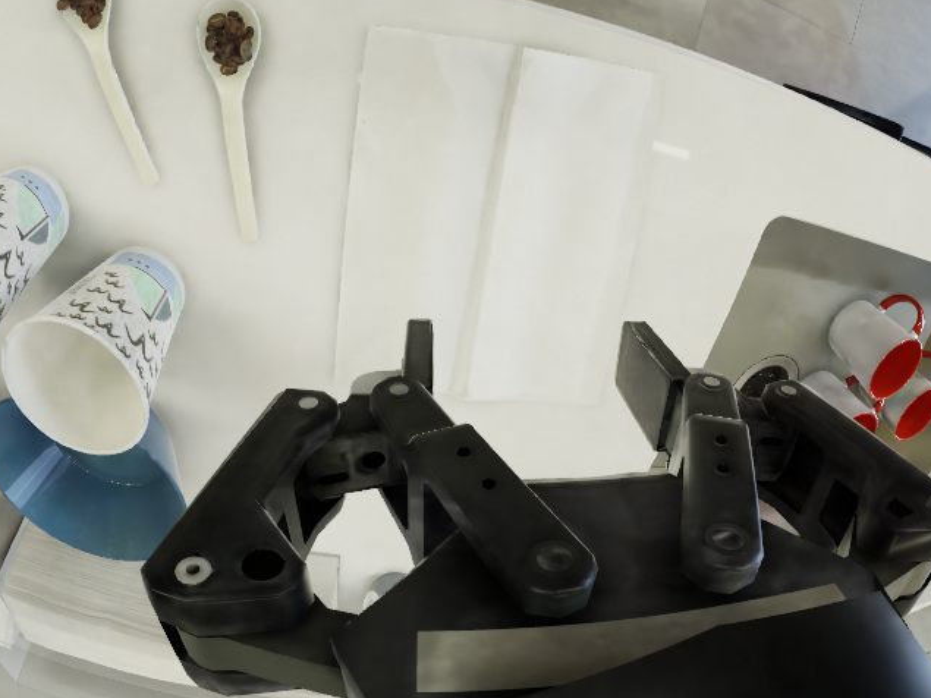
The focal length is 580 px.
pixel x=258, y=41 lateral position vs fingertips (millimeters):
left by 119
the paper cup at x=79, y=381 side relative to gripper (left/right):
left
required lateral move for pixel x=398, y=195:
left
gripper lateral delta to pixel x=50, y=338 (millimeters):
left by 252
fingertip distance (the white napkin at x=478, y=244) (millimeters):
189
the paper cup at x=79, y=381 forward offset from the fingertips along the gripper's pointing direction (millimeters):
113
